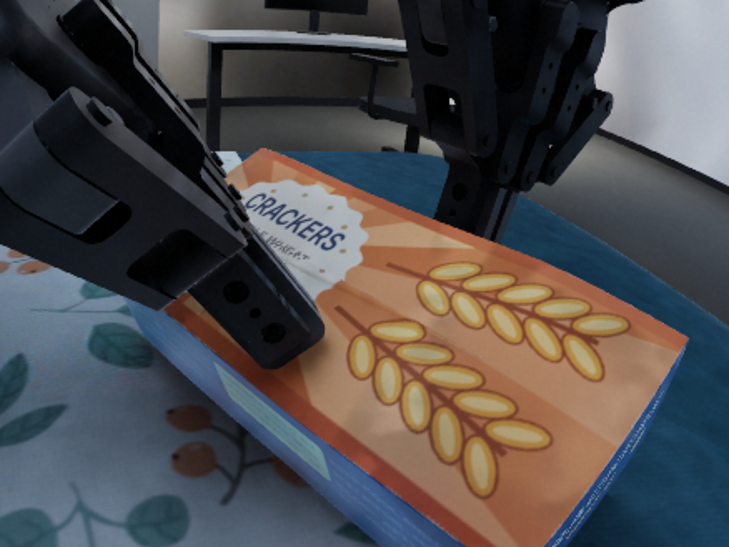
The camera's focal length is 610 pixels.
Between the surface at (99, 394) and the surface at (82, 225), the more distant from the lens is the surface at (99, 394).
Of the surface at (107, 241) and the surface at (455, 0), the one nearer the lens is the surface at (107, 241).
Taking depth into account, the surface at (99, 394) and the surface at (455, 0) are 19.1cm apart.
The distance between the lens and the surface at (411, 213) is 21.8cm.
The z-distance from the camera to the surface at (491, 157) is 20.7cm.
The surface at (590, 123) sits 24.3cm from the camera.
